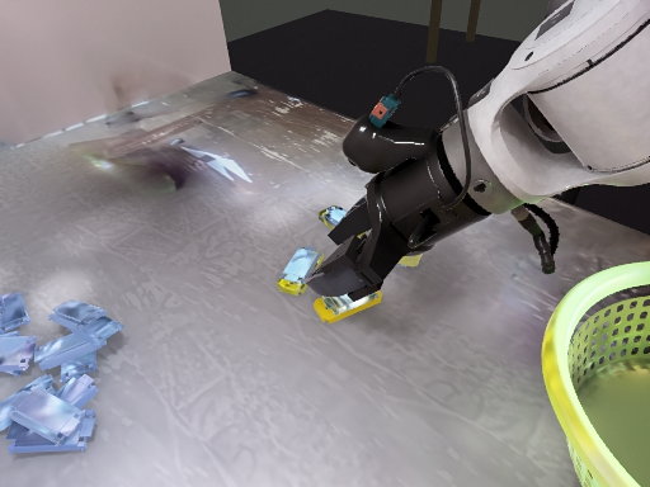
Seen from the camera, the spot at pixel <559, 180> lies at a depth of 28.4 centimetres.
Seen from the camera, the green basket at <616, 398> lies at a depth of 33.6 centimetres.
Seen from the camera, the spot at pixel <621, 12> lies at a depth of 20.6 centimetres.
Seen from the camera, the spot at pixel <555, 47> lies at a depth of 22.3 centimetres.
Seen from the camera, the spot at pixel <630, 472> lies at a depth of 29.6 centimetres.
